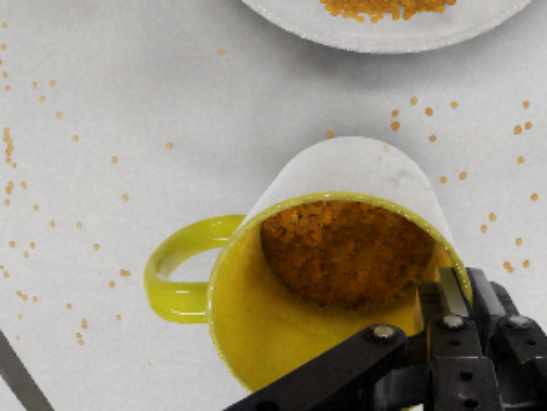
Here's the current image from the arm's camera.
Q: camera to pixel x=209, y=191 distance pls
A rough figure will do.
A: approximately 10 in
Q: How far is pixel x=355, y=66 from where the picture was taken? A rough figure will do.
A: approximately 9 in
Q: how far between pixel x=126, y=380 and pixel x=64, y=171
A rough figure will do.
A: approximately 6 in
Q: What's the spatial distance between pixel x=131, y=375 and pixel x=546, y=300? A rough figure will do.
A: approximately 11 in
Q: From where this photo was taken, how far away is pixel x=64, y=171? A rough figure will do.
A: approximately 11 in
